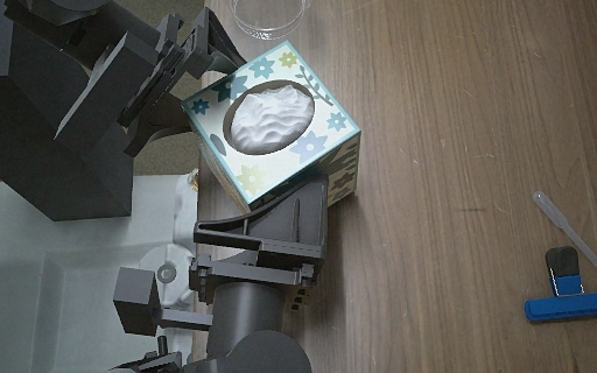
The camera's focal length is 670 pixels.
<question>What is the Euclidean distance between the floral tissue box near (274, 70) and the spot at pixel (386, 247) in inches?</question>
<answer>8.0</answer>
<question>Distance to the spot at pixel (56, 233) exceeds distance to the clear plastic pipette near (553, 210) by how much in inches?</question>
<answer>21.7</answer>
<question>Along the viewing direction, how far away is the floral tissue box near (274, 70) in inches?</question>
<answer>22.6</answer>
<question>Looking at this photo, is the spot at pixel (55, 229) farther from the camera than the spot at pixel (559, 53)?</question>
<answer>Yes.</answer>
<question>Which of the spot at pixel (386, 247) and the spot at pixel (272, 136) is at the front, depth-wise?</question>
<answer>spot at pixel (272, 136)</answer>
<question>What's the distance between the clear plastic pipette near (553, 210) and the spot at pixel (56, 233) in inches?</question>
<answer>34.3</answer>
<question>Tell me how far into the scene the spot at pixel (250, 81) sits, measured from the camera. Measure in inches.</question>
<answer>22.4</answer>
